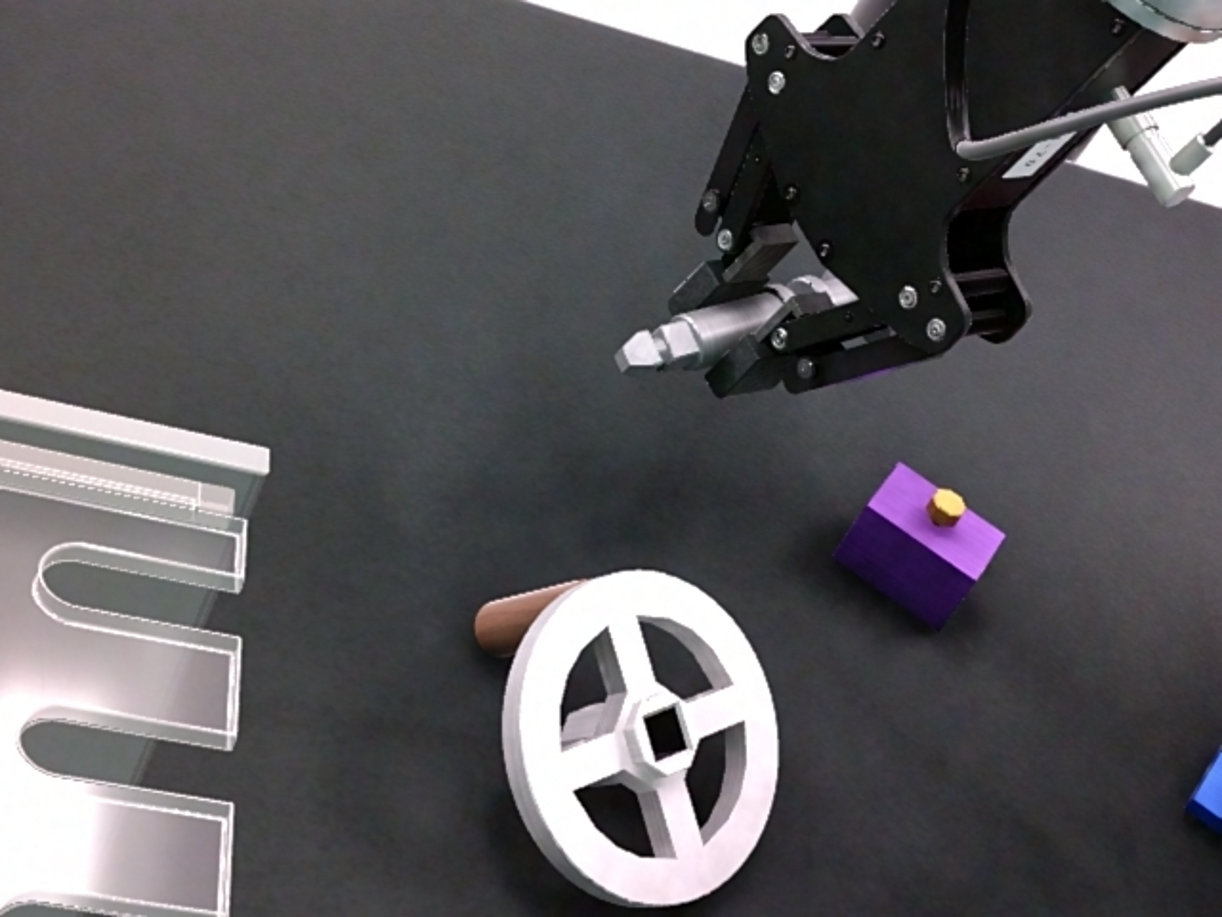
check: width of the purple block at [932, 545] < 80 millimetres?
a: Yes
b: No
a
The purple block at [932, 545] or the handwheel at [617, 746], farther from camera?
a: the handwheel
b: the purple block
b
